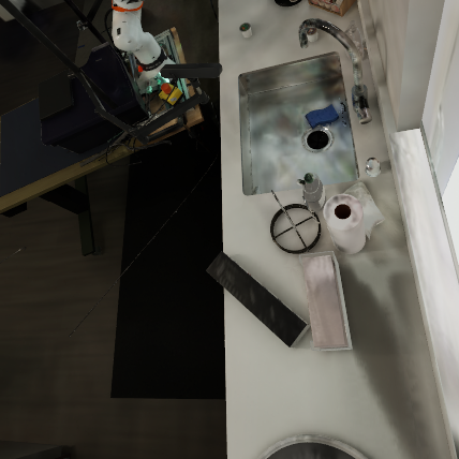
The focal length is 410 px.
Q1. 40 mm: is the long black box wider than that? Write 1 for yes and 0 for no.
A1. 1

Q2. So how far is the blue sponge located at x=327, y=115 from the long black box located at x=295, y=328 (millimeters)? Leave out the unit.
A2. 872

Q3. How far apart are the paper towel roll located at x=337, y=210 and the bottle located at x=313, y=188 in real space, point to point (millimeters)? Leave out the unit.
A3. 134

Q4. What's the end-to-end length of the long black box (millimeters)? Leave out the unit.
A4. 363

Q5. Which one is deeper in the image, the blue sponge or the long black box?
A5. blue sponge

